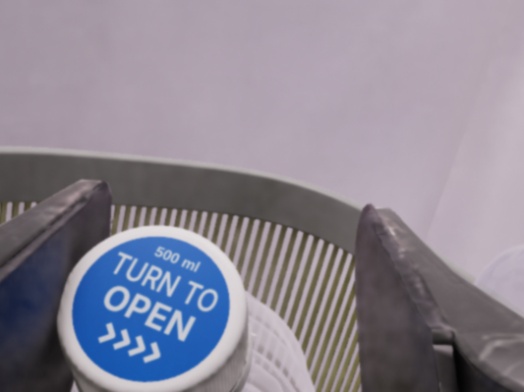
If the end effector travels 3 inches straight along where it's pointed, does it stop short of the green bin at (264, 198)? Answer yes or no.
yes

